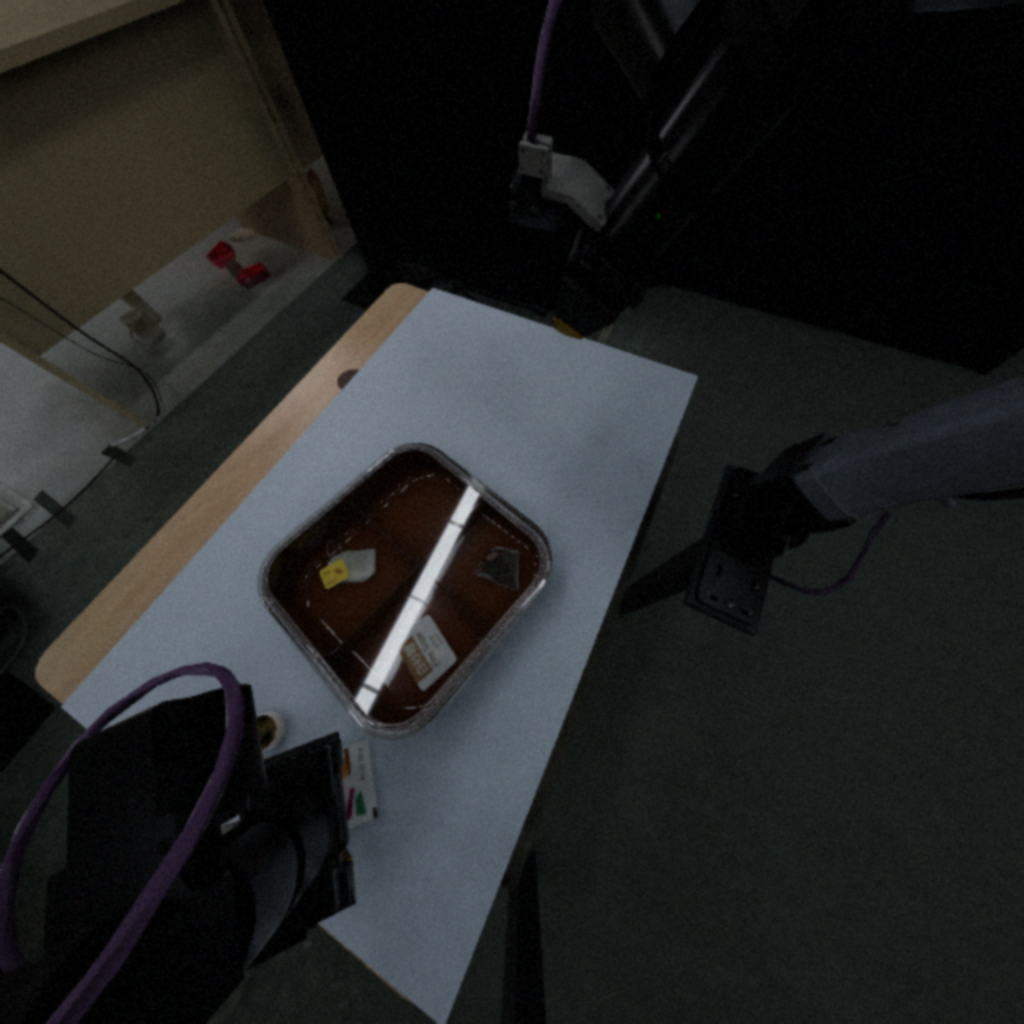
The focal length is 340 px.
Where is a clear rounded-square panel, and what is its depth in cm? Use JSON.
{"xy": [410, 597], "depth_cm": 35.1}
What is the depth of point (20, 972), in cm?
10.1
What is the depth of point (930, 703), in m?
0.87
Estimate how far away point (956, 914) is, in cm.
71.6
